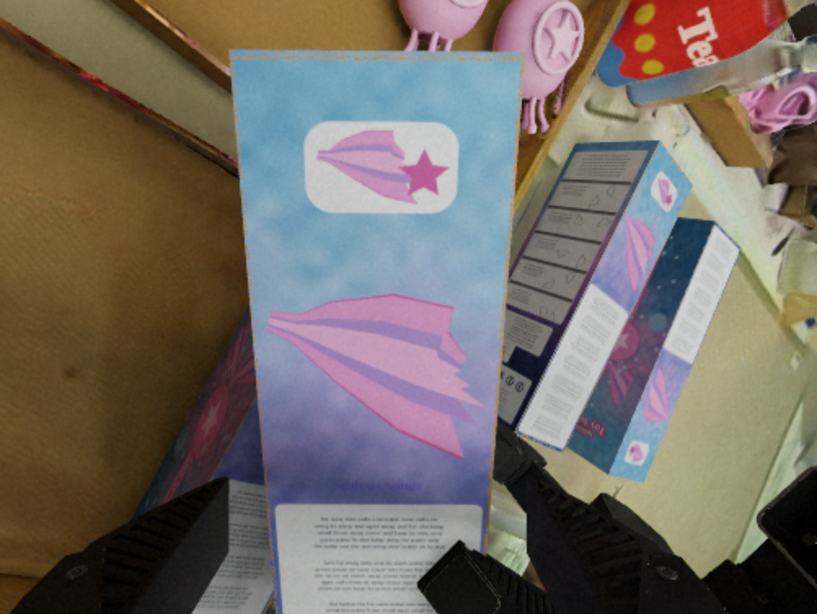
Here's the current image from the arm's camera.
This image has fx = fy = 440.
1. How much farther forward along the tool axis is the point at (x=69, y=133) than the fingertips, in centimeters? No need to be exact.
10 cm
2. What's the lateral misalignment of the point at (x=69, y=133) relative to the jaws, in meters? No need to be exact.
0.21 m left
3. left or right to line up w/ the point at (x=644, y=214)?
right
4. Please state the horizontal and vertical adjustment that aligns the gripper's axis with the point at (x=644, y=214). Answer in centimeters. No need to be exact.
26 cm right, 14 cm up
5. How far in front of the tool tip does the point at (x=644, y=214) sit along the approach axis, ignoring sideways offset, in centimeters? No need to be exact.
26 cm
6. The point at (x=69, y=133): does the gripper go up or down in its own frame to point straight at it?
up
